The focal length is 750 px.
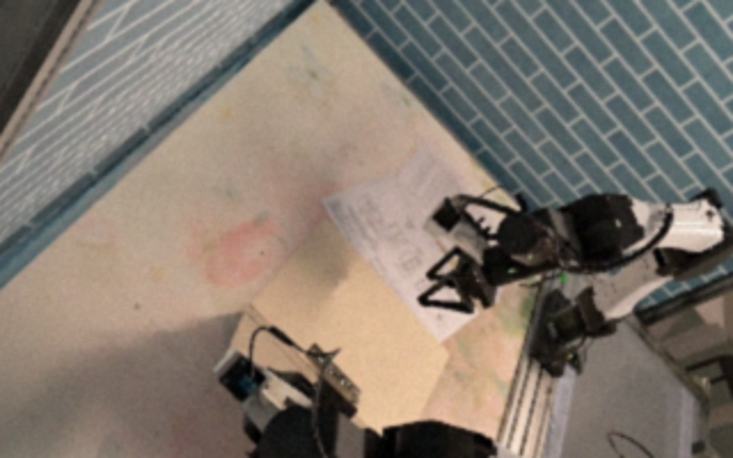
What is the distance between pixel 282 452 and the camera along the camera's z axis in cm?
56.6

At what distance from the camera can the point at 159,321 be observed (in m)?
0.899

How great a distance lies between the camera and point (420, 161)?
1.445m

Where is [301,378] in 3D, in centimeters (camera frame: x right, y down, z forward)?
(-6.3, 14.3, 70.6)

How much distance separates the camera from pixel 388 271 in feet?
4.027

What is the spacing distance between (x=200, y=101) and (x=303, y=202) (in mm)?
219

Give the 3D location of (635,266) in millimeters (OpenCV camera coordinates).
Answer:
(427, 62, 1215)

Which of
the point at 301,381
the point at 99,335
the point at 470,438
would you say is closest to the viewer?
the point at 470,438

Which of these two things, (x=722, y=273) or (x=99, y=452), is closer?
(x=99, y=452)

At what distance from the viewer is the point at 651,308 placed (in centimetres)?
173.1

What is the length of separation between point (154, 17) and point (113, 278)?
42.5 cm

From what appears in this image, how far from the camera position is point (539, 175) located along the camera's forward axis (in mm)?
1634

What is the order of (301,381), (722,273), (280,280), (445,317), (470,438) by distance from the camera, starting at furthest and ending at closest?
(722,273)
(445,317)
(280,280)
(301,381)
(470,438)

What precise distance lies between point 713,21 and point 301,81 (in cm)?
71.9

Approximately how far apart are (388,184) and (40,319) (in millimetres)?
689

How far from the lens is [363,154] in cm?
133.9

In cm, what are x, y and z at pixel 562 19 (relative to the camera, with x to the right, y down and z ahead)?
(36.0, -38.5, 143.3)

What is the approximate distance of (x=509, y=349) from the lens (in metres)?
1.355

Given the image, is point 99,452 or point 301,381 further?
point 99,452

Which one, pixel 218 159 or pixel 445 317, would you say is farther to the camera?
pixel 445 317

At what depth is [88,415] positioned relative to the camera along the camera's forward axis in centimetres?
78.4

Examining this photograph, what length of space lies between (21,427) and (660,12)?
1218mm

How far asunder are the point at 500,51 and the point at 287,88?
467mm
